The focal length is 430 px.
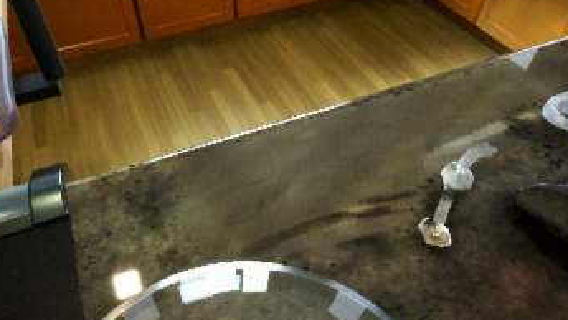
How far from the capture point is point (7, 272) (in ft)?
0.873

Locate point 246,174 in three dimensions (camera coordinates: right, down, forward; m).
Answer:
(-0.032, 0.012, 0.338)

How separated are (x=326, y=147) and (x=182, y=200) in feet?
0.417

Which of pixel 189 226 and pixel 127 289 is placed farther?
pixel 189 226

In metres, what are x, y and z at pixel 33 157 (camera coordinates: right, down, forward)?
(-0.974, -0.009, 1.555)

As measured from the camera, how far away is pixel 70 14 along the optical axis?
168.8 centimetres

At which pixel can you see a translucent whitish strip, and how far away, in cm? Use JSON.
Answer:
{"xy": [451, 178], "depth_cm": 31.7}

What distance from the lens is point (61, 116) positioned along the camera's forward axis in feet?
5.647

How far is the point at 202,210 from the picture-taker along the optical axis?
31.1 centimetres

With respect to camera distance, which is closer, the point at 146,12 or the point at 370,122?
the point at 370,122

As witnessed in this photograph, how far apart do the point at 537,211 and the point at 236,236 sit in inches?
8.18

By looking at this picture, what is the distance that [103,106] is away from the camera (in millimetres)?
1774

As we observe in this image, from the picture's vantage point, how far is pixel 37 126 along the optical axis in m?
1.674

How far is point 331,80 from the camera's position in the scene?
195.3cm

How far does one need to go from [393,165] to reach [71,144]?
5.150 ft

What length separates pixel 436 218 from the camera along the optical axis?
311mm

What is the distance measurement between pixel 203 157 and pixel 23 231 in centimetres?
14.6

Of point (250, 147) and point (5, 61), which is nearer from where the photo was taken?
point (250, 147)
